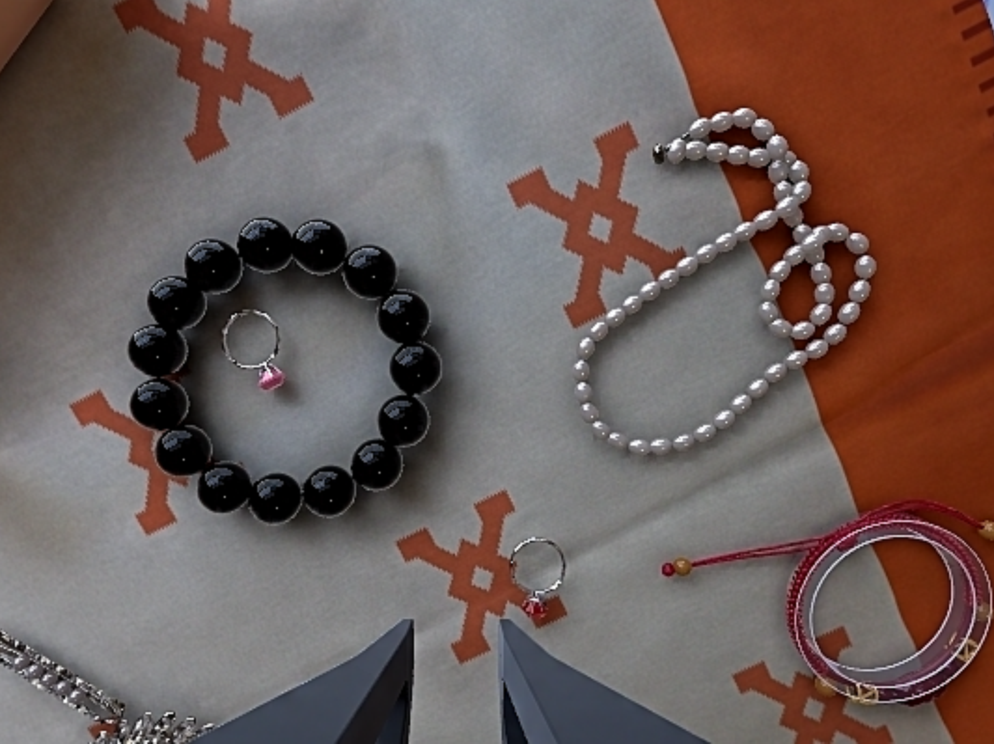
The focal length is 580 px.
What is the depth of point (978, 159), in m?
0.168
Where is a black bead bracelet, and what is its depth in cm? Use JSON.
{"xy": [319, 248], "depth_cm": 15.7}
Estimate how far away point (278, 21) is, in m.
0.164
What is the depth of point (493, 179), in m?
0.169
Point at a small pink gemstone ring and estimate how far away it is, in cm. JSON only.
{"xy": [273, 375], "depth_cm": 17.0}
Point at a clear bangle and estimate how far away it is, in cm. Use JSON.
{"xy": [976, 618], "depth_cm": 17.8}
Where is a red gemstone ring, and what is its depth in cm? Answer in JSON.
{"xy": [534, 603], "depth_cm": 18.2}
